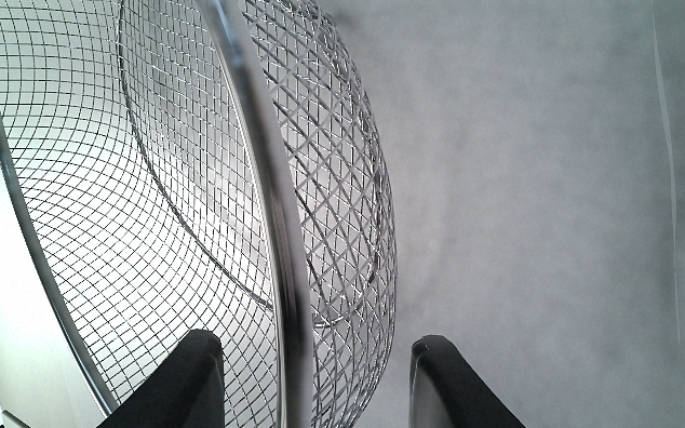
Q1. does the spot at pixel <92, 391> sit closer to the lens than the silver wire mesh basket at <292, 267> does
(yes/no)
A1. No.

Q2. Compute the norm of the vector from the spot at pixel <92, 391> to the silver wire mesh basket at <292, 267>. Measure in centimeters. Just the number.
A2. 19.6

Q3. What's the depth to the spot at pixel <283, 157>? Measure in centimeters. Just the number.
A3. 11.9

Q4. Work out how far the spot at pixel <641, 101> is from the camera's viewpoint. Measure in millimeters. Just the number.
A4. 132

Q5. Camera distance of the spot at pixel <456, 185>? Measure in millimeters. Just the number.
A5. 179

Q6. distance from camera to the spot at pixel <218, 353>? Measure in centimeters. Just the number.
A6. 11.4

